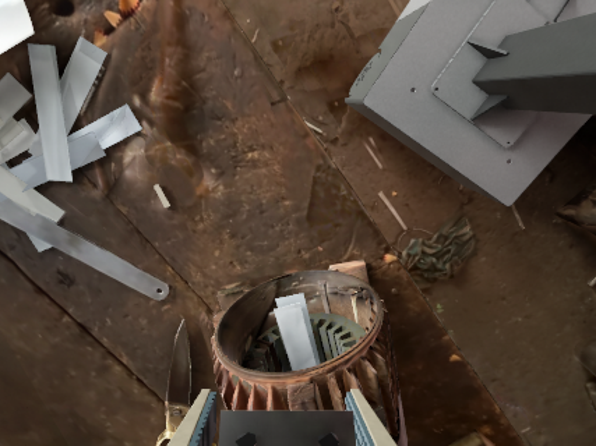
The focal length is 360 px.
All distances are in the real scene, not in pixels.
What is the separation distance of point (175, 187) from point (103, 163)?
68 mm

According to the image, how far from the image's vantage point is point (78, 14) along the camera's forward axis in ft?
0.943

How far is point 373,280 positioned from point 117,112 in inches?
11.62

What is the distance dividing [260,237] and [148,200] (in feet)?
0.374

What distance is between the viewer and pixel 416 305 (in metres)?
0.400

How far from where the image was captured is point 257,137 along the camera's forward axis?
330mm

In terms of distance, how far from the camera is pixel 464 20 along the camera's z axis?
2.770 ft

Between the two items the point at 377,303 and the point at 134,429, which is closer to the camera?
the point at 377,303

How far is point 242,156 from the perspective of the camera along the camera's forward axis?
33.4cm

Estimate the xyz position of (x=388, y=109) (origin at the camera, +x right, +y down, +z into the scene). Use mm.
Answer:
(219, -276, 898)

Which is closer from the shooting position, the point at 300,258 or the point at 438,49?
the point at 300,258

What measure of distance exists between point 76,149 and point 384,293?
334 mm

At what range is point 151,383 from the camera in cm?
41.4

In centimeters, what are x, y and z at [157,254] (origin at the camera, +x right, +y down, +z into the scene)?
(-14.4, 3.2, 36.1)

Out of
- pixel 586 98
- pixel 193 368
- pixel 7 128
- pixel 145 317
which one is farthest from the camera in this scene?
pixel 586 98

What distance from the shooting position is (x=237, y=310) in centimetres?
32.9

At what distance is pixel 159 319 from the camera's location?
1.268ft
